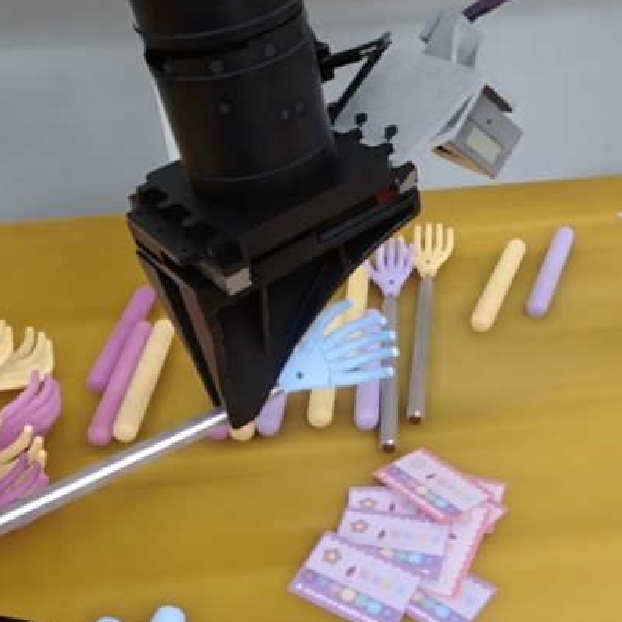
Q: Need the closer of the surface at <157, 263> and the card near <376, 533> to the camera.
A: The surface at <157, 263>.
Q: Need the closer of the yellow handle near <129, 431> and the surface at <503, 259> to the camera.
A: The yellow handle near <129, 431>.
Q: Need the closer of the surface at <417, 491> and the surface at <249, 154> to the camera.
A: The surface at <249, 154>.
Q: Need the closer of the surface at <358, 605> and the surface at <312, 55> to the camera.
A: The surface at <312, 55>.
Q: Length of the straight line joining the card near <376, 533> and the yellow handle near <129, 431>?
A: 15.3 cm.
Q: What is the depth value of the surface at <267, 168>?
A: 29.3 cm.
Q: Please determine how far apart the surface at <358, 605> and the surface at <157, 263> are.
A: 16.9 cm.
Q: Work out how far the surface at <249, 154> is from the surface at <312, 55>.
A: 4.1 cm.
